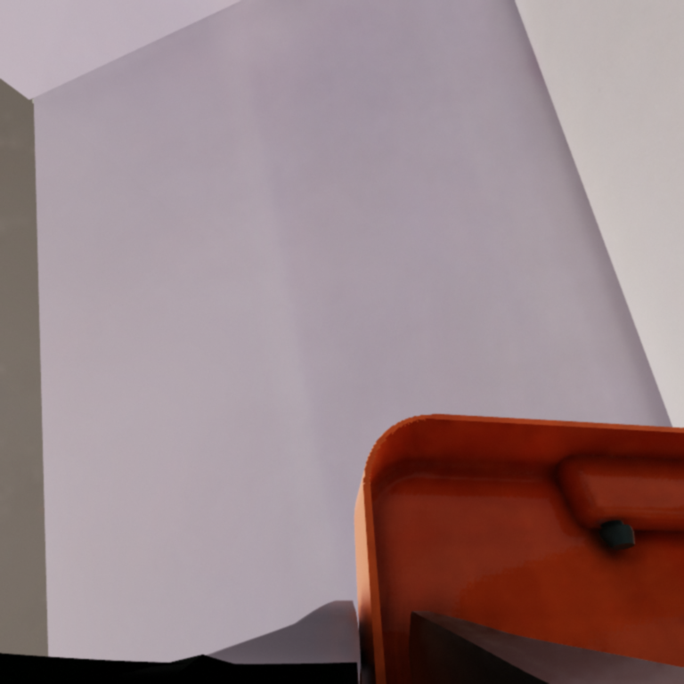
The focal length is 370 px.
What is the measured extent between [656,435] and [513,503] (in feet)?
0.158

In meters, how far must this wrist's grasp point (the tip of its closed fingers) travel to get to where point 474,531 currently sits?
0.041

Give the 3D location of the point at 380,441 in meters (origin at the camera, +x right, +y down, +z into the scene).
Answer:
(0.010, 0.026, 0.096)

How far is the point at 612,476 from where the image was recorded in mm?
114

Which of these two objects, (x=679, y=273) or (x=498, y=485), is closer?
(x=498, y=485)

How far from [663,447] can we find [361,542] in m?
0.104

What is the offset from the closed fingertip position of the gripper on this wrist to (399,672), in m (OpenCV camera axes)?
(0.005, 0.020, 0.003)

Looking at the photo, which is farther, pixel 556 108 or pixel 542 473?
pixel 556 108

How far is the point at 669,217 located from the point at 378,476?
1.338ft

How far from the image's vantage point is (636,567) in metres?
0.105

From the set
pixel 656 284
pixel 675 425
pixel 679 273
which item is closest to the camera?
pixel 679 273

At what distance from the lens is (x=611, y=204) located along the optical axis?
42.7 cm

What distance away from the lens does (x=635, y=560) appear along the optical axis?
106mm

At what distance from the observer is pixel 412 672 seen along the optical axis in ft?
0.256

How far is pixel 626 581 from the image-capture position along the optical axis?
10.2cm

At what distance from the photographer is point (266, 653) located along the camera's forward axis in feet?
0.110

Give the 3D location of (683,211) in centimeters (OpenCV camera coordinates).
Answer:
(30.4, -11.6, 32.5)

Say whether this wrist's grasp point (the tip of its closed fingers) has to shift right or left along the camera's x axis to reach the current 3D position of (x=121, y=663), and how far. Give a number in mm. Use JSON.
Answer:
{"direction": "left", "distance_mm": 16}

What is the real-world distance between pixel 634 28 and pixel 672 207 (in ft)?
0.539

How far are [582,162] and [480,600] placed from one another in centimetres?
54.6

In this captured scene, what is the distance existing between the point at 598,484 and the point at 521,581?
39 mm

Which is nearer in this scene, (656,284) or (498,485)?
(498,485)

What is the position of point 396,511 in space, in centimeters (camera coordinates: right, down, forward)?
(1.6, 5.0, 10.8)

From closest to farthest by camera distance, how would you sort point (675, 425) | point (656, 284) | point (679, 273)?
point (679, 273) < point (656, 284) < point (675, 425)

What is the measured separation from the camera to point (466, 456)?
117 mm

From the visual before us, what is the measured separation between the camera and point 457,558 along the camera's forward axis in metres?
0.101

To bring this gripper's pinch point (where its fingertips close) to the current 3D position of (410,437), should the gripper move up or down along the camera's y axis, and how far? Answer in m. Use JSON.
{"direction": "up", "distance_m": 0.026}
